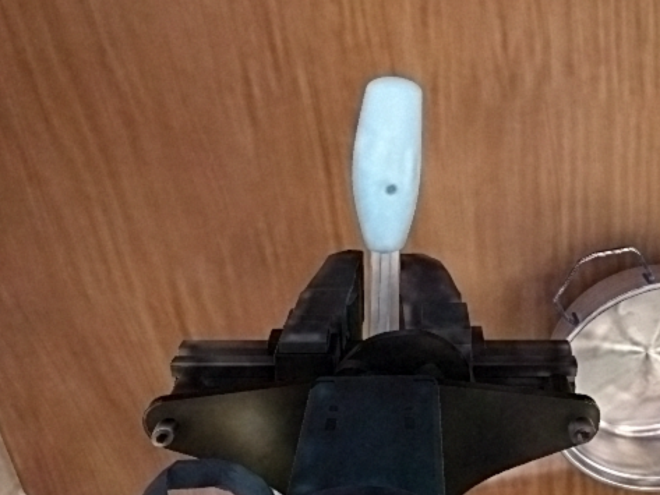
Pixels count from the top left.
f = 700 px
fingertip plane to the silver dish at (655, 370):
73 mm
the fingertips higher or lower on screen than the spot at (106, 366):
higher
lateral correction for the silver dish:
right
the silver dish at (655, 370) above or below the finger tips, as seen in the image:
below
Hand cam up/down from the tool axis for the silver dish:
down
